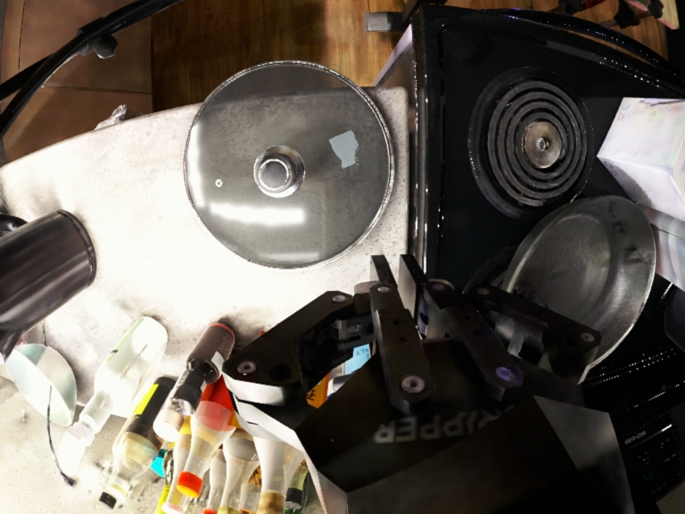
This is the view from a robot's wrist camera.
> between point [326, 453] and point [77, 198] which is further from camera
Reply in plain English.
I'd go with point [77, 198].
> How far into the scene is the clear spray bottle near [132, 356], counting from the camera? (Unit: centimetres) Reply in plain English.
The depth is 37.6 centimetres.
> Which has the larger depth value, point [601, 223] or point [582, 356]? Reply in plain English.
That would be point [601, 223].
> How far into the scene is point [449, 228], counting from the camera? (Unit: centimetres) Reply in plain English.
35.4 centimetres, roughly.
> i need the depth for point [523, 237]
(Unit: centimetres) Reply in plain English.
Roughly 35.8 centimetres.
> What's the range from the camera to point [491, 200]? (Unit: centimetres) Reply in plain English.
Roughly 33.6 centimetres.
> Please determine how far apart the clear spray bottle near [132, 356] and point [77, 198] are. (Unit: centimetres) Reply in plain English.
Around 26.5 centimetres.
> How far do you reckon point [582, 356] is from point [449, 228]? (Unit: centimetres) Reply in plain English.
Estimated: 28.4 centimetres.
